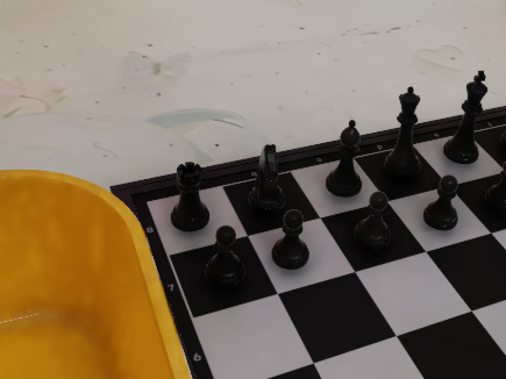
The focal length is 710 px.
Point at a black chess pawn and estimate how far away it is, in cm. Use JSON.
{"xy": [503, 191], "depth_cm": 33.8}
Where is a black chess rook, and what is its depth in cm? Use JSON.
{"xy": [190, 184], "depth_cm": 30.1}
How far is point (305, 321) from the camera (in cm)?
27.9
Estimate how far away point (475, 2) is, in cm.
57.6
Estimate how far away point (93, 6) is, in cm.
51.8
